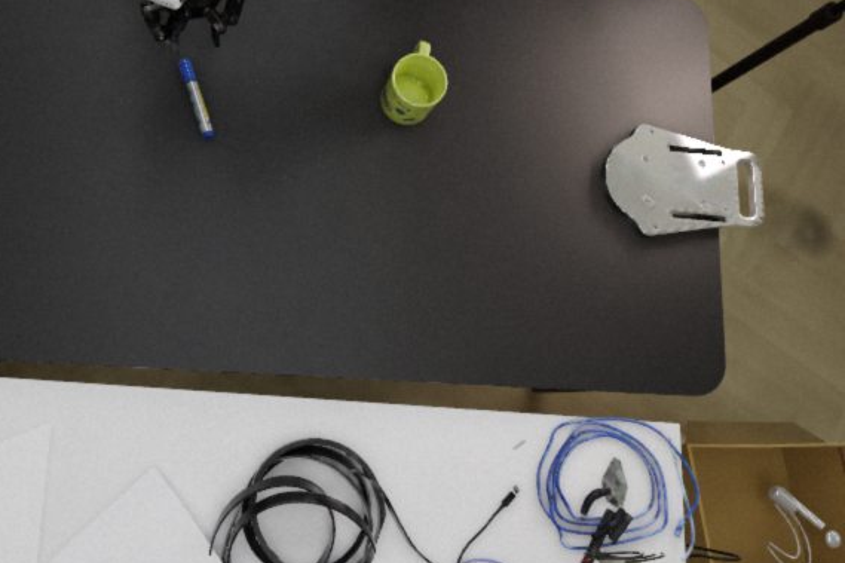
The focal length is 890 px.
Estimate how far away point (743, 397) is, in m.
2.228
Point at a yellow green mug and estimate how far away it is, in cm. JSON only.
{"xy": [422, 86], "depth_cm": 143.9}
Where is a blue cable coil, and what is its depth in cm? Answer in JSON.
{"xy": [551, 513], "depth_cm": 134.7}
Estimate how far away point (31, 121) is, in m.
1.317
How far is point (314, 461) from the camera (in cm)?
128.1
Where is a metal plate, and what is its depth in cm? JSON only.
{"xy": [660, 189], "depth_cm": 146.7}
